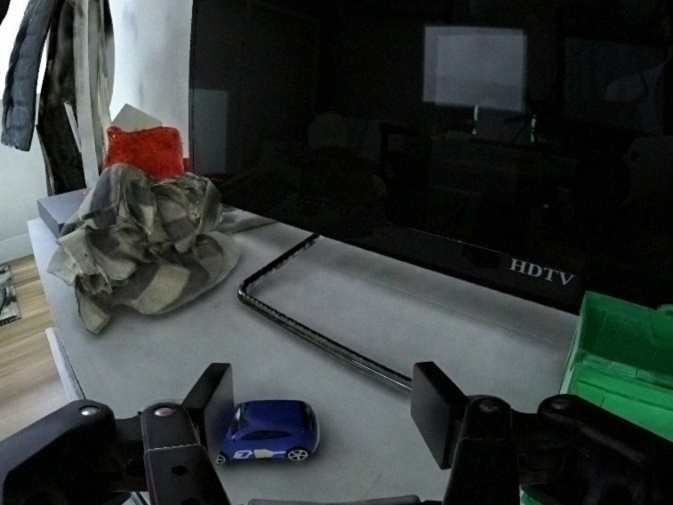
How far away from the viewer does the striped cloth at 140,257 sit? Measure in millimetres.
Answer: around 287mm
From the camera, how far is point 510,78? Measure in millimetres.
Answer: around 209mm
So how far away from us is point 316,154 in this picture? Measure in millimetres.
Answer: around 336mm
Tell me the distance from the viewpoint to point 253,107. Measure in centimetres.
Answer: around 37.6cm
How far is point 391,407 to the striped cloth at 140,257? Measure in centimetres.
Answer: around 23.9cm
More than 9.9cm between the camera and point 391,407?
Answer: yes
